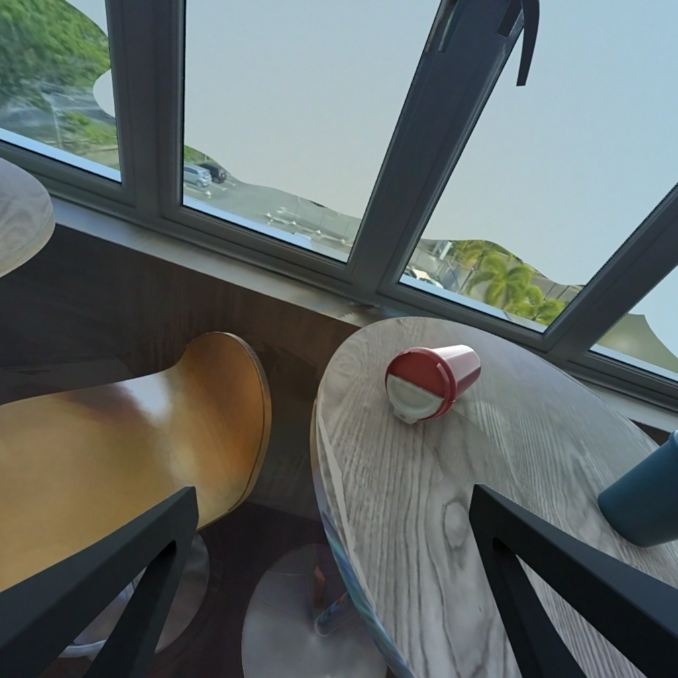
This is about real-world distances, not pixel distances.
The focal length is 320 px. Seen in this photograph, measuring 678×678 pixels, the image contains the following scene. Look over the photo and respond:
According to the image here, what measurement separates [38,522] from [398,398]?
531 mm

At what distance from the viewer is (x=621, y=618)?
52 millimetres

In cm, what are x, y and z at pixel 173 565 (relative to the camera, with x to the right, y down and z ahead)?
(-4.5, 6.2, 8.7)

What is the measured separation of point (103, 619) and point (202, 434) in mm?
768

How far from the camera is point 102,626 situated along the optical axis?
2.896ft

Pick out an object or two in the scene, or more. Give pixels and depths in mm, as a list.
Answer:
- teal blue cup (648, 494): 330 mm

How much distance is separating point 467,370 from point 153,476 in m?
0.54

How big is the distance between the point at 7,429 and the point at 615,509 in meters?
0.88

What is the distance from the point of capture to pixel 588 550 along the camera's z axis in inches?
2.54

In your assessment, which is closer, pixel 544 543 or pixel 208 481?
pixel 544 543

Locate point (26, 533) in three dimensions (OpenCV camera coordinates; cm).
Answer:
(-42.6, 26.6, 43.3)

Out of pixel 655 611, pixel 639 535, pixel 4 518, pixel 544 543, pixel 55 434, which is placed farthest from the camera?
pixel 55 434

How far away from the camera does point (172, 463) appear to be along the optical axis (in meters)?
0.57

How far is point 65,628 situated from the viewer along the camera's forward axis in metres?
0.05

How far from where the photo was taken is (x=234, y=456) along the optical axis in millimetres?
573

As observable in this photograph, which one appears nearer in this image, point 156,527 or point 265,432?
point 156,527

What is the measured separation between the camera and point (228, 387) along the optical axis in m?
0.61

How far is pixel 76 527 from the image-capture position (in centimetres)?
45.6
